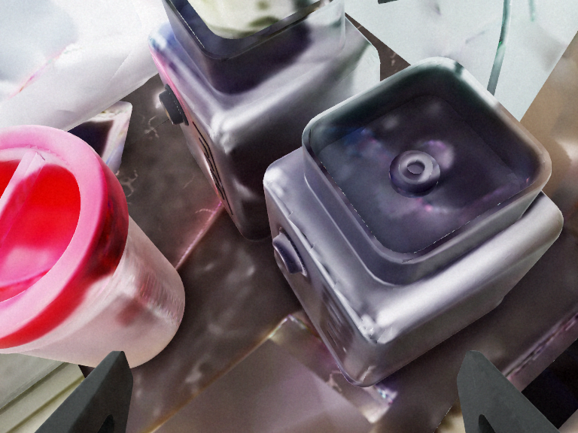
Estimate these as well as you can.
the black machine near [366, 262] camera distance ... 12.2 in
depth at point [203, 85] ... 16.2 in
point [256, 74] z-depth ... 14.8 in
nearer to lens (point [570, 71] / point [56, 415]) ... Point [56, 415]
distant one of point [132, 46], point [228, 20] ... Point [132, 46]
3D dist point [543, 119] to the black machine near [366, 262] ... 11.6 in
